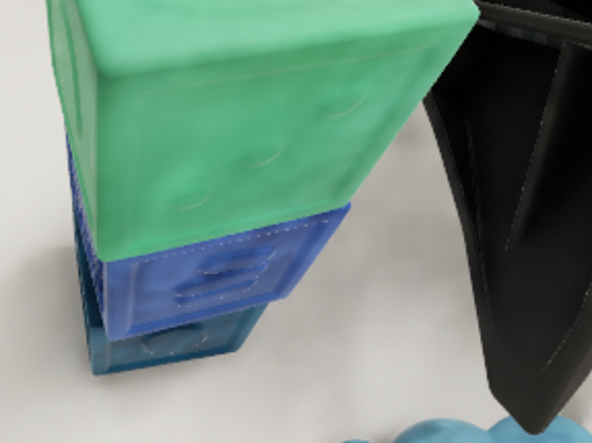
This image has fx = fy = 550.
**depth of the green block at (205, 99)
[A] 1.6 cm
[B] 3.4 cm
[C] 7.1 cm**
C

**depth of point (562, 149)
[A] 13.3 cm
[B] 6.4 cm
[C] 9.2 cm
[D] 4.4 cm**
A

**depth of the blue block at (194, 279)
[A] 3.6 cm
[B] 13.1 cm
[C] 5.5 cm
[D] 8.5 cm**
B

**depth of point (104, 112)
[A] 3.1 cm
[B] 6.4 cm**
B

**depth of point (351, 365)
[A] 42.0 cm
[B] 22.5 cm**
B

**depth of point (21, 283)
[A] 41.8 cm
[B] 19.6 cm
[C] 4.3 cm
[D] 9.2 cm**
B

